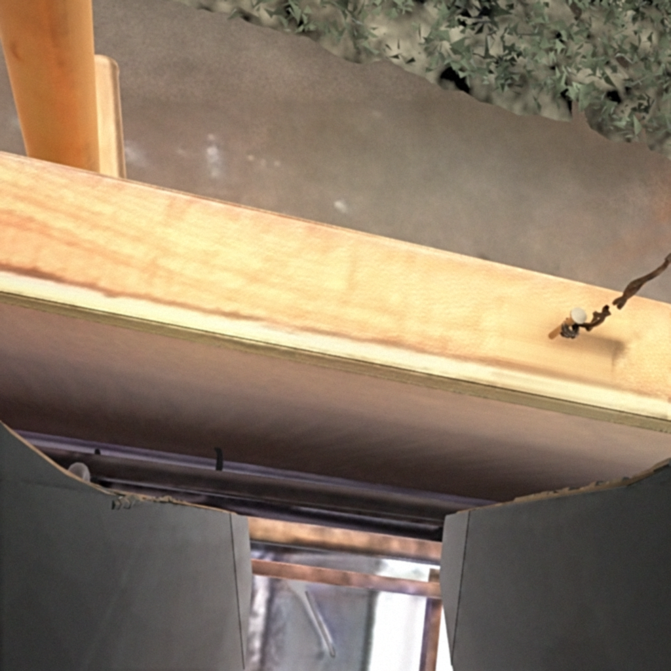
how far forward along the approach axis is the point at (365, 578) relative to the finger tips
14.8 centimetres or so.
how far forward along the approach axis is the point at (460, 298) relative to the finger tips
16.7 centimetres or so.
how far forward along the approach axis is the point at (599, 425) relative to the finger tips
15.7 centimetres or so.
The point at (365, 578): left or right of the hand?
right
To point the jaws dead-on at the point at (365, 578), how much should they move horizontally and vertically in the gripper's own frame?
To center the point at (365, 578) on the tool axis, the gripper moves 1.1 centimetres to the right and 15.8 centimetres down.
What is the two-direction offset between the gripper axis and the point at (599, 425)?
Aligning the claw with the point at (599, 425) in gripper coordinates takes 9.6 centimetres to the right and 9.2 centimetres down.
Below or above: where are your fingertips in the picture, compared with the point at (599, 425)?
The fingertips appear below the point at (599, 425) in the picture.
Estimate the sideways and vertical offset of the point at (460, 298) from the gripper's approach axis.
The gripper should go 4.3 centimetres to the right and 4.6 centimetres down.
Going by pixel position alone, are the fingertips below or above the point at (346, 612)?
The fingertips appear above the point at (346, 612) in the shot.
